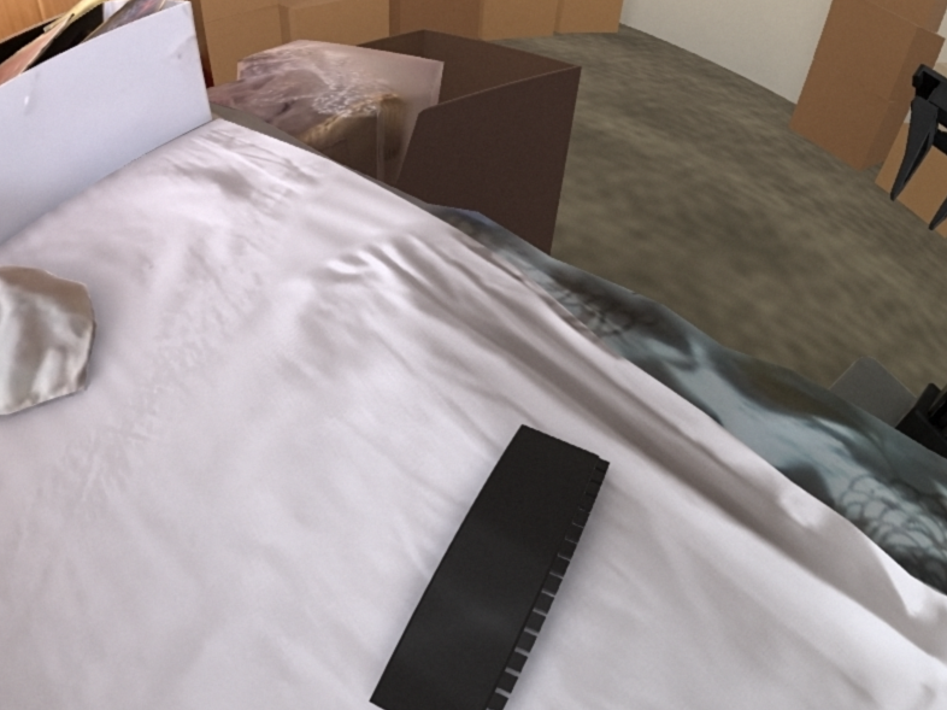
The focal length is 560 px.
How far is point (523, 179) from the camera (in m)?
0.663
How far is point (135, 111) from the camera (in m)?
0.280
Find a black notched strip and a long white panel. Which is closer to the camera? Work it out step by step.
Black notched strip: at (447, 687), depth ~ 13.5 cm
Long white panel: at (109, 77), depth ~ 24.8 cm
Depths: 13.5 < 24.8
Answer: black notched strip
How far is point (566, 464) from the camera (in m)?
0.181
